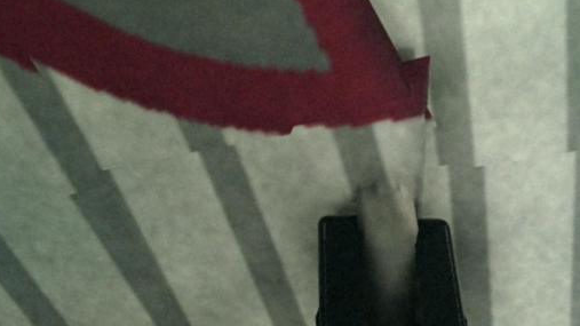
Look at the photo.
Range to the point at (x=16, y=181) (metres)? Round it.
0.13
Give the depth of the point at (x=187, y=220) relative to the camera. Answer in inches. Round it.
5
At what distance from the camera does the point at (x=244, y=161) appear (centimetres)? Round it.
12
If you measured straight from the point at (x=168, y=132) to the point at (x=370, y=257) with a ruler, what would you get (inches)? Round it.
2
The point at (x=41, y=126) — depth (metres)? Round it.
0.12
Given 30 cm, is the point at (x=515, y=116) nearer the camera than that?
Yes.
